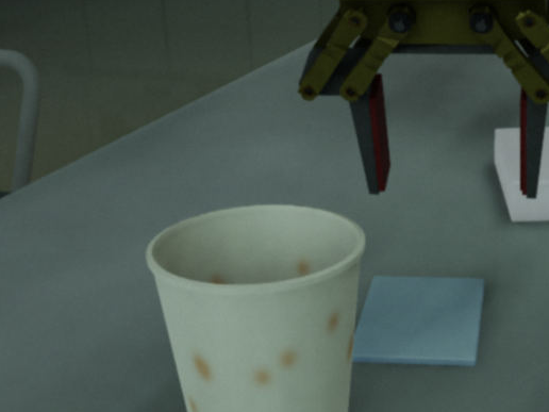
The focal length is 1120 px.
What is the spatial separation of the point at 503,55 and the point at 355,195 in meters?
0.222

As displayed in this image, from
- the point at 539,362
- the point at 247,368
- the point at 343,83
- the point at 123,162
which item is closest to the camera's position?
the point at 247,368

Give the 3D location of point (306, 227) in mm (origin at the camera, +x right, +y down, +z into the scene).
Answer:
(12, 8, 422)

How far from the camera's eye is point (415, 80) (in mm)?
941

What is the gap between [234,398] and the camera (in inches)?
14.99

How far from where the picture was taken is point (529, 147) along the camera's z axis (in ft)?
1.683

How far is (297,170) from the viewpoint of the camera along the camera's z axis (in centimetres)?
73.8

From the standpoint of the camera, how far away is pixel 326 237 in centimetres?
41.7

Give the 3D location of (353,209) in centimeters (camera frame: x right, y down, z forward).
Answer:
(4.7, 0.2, 66.5)

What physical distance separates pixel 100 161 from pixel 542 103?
377 millimetres

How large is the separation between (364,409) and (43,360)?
0.152 m

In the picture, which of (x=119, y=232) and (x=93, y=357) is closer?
(x=93, y=357)

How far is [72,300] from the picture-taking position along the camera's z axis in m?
0.570

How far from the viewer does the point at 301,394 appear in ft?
1.251

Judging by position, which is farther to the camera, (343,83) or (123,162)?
(123,162)

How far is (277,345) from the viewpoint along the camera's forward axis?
370 mm

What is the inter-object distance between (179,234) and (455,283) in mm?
185
